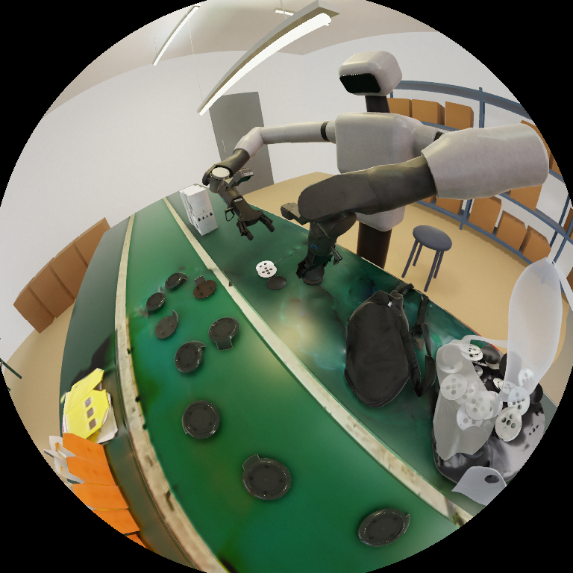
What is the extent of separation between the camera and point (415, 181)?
202mm

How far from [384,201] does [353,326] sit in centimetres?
28.8

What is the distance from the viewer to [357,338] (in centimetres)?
41.1

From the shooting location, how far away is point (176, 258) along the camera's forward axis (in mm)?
845

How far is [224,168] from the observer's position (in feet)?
1.941

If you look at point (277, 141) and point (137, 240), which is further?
point (137, 240)

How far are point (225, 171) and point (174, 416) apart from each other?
2.376 feet

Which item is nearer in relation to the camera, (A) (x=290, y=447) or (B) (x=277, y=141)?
(A) (x=290, y=447)

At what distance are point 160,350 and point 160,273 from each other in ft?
1.374

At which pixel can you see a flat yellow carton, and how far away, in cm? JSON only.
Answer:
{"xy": [99, 412], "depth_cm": 31.0}

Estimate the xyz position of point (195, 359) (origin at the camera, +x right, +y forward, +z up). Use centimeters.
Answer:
(-22.2, 44.7, -18.0)

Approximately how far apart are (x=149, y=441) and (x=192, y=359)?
0.249 metres

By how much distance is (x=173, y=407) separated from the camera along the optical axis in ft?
1.223

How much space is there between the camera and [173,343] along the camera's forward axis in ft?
1.672

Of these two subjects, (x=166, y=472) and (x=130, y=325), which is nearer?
(x=166, y=472)

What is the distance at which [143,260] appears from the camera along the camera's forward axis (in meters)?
0.901

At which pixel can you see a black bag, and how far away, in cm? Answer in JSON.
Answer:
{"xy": [384, 341], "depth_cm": 37.7}

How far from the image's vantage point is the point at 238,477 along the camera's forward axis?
0.854ft

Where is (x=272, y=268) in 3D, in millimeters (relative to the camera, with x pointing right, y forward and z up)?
(-46, 683, 59)
